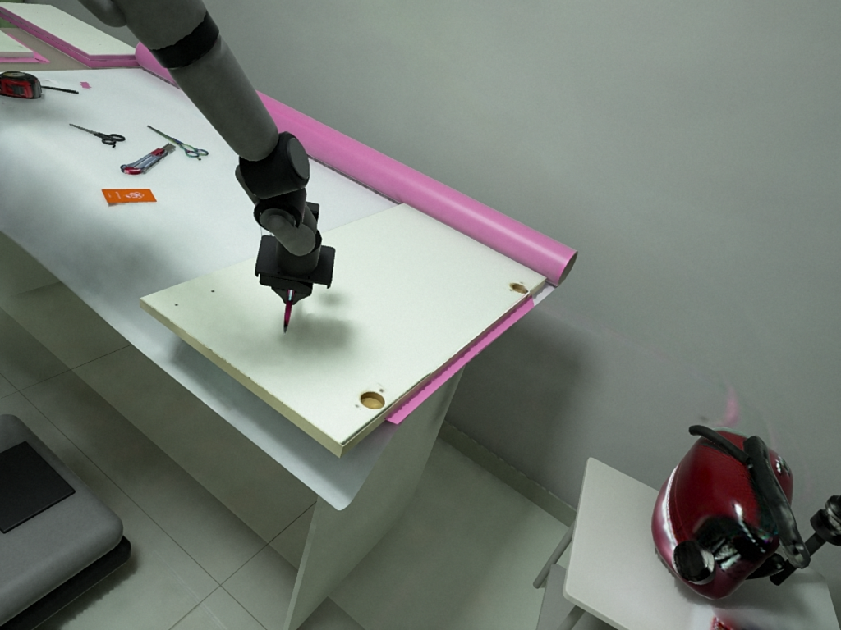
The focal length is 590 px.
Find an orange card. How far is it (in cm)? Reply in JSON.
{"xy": [133, 193], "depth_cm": 112.0}
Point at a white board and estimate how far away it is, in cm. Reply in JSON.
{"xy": [83, 32], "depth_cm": 173.6}
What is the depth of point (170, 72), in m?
0.542
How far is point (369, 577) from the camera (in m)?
1.549
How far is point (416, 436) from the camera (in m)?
1.402
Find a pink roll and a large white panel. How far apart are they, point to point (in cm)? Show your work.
Pink roll: at (485, 223), depth ≈ 128.8 cm
Large white panel: at (422, 328), depth ≈ 97.2 cm
Gap in the image plane ≈ 26.4 cm
Depth gap = 128.8 − 97.2 = 31.6 cm
Straight-line distance = √(gap in the image plane² + depth gap²) = √(26.4² + 31.6²) = 41.2 cm
